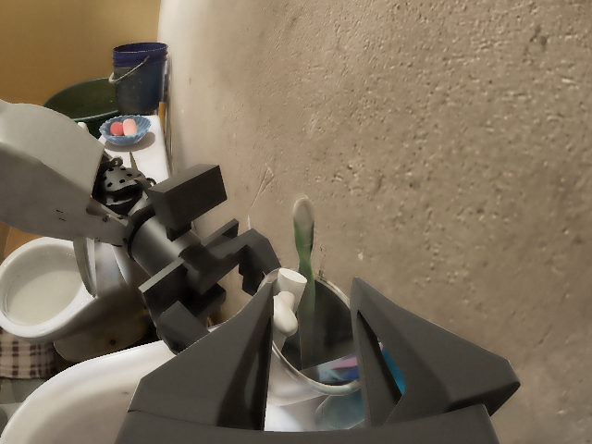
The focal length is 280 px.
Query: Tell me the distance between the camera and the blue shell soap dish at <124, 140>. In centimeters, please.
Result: I'd say 49.6 centimeters.
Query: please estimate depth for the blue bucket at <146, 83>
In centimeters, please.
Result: It's about 72.5 centimeters away.
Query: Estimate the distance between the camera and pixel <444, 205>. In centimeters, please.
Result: Pixel <444, 205> sits about 12.1 centimeters away.
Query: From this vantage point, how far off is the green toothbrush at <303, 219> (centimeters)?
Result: Maybe 14.9 centimeters.
